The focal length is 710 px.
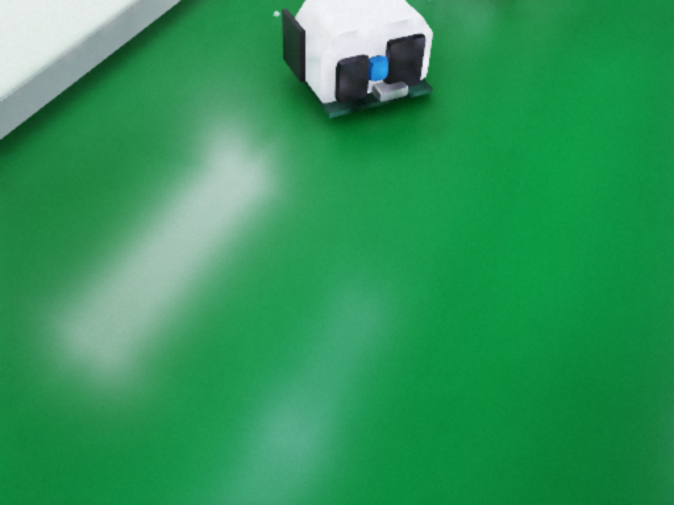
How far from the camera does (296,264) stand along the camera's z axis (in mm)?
151

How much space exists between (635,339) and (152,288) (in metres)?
0.097

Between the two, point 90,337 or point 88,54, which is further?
point 88,54

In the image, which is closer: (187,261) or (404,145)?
(187,261)

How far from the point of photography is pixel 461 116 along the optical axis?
0.189 m

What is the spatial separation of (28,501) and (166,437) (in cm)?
2.3

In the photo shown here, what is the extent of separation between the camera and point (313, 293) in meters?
0.145

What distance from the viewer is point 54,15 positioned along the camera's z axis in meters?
0.200

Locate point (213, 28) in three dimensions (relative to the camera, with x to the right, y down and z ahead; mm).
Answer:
(-38, -69, 217)

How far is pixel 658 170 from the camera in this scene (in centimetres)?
17.6

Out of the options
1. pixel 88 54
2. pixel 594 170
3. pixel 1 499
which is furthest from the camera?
pixel 88 54

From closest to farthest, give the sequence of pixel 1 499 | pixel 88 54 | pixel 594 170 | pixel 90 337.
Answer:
1. pixel 1 499
2. pixel 90 337
3. pixel 594 170
4. pixel 88 54

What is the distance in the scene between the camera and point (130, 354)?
134 mm

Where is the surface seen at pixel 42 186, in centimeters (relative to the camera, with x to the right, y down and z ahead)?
(-6.9, -1.6, 16.5)

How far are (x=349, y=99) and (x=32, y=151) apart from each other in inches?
3.16

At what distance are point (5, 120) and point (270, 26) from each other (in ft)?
0.273

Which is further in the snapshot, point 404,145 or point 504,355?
point 404,145

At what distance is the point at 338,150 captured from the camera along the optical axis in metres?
0.178

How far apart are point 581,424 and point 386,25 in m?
0.106

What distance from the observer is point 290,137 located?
0.181 meters

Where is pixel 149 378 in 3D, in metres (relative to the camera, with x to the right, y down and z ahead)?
(-0.034, 0.023, 0.130)

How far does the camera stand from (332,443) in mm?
122

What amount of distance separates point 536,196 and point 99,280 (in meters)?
0.101
